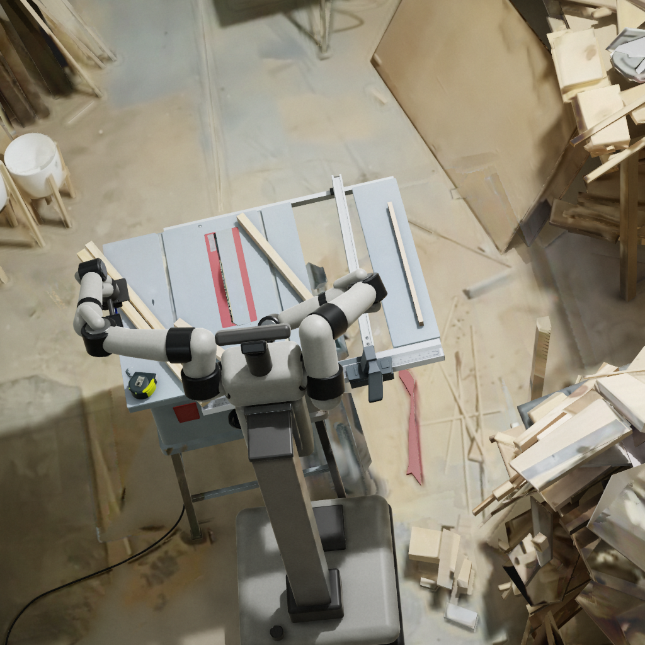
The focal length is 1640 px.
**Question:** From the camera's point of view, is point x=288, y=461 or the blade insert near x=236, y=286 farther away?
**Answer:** blade insert near x=236, y=286

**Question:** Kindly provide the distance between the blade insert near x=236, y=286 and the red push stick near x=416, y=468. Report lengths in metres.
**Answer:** 0.99

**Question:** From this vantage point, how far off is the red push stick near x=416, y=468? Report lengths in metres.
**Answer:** 5.27

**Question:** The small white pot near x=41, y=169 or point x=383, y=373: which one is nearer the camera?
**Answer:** point x=383, y=373

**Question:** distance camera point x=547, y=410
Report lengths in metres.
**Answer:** 4.20

